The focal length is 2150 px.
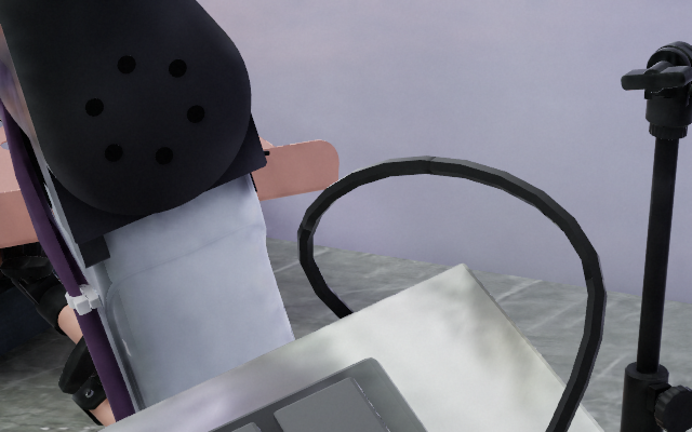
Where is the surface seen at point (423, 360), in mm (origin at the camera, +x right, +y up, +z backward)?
(16, -30, -441)

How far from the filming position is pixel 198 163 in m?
0.616

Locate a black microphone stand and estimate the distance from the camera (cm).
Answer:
(669, 108), 91.1 cm

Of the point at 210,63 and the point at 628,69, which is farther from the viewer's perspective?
the point at 628,69

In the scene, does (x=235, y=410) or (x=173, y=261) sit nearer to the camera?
(x=235, y=410)

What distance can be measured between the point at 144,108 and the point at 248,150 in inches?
1.61

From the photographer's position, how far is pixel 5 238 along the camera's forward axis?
125.2cm

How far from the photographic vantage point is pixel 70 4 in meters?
0.586

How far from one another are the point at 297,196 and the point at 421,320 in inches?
43.28

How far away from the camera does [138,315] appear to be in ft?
2.120

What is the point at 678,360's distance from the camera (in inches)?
53.98

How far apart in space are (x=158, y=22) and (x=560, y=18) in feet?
2.873

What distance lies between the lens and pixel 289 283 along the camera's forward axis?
147.1cm

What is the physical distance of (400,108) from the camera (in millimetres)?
1506

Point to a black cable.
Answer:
(599, 298)

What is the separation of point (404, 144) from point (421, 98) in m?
0.035

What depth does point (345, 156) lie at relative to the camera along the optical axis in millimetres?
1529

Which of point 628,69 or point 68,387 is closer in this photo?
point 68,387

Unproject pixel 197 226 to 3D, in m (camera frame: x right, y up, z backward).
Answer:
(-0.044, -0.003, -0.637)
